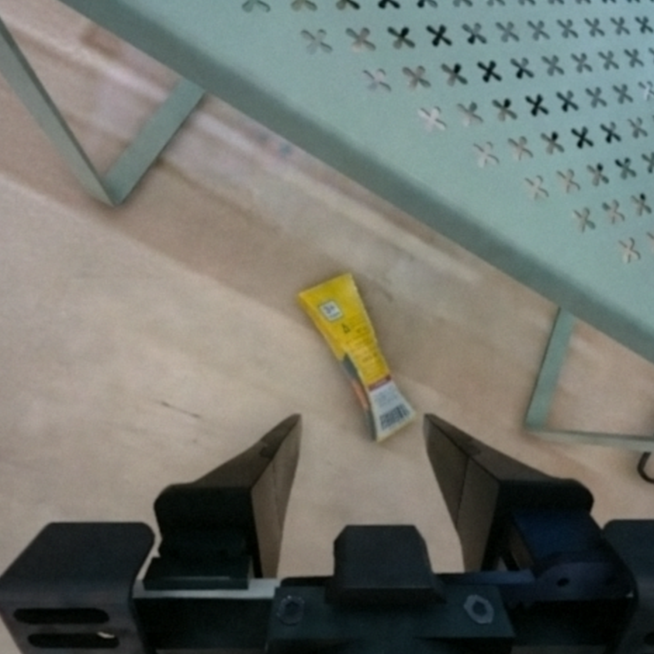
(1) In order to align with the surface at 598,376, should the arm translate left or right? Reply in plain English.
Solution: To bring the tool in line with the surface at 598,376, nudge it right.
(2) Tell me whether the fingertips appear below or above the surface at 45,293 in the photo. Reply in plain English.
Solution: The fingertips appear below the surface at 45,293 in the photo.
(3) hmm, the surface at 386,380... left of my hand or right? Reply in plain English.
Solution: The surface at 386,380 is positioned to the gripper's right.
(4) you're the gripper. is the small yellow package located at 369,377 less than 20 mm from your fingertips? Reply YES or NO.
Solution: NO
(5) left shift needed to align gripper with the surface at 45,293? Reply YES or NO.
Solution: YES
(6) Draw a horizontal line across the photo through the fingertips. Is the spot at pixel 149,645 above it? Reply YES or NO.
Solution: NO.
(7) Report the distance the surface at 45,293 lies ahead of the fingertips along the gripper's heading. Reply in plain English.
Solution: The along-axis distance from the fingertips to the surface at 45,293 works out to 4.0 cm.
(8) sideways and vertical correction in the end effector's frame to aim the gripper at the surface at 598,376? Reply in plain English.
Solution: The alignment correction needed for the surface at 598,376 in the gripper frame is 18.4 cm to the right and 3.2 cm down.
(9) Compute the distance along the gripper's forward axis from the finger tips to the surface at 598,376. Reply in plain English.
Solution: Only counting the approach direction, the surface at 598,376 is forward of the fingertip plane by 10.0 cm.
